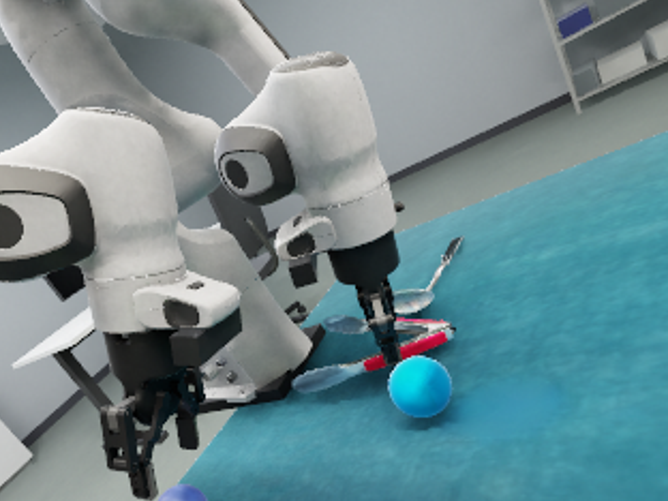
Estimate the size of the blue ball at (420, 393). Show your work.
Real size ≈ 6.0 cm
Edges: (420, 355), (420, 416)
Apparent size = 416 − 355 = 61 px
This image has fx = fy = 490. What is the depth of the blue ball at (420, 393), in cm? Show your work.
Depth = focal length × real size ÷ apparent size = 490 × 6.0 ÷ 61 = 48.2 cm
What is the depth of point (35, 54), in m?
0.60
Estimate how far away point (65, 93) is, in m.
0.61
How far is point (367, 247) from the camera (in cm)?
50.3
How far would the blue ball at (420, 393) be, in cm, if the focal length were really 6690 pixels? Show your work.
Depth = focal length × real size ÷ apparent size = 6690 × 6.0 ÷ 61 = 658.0 cm
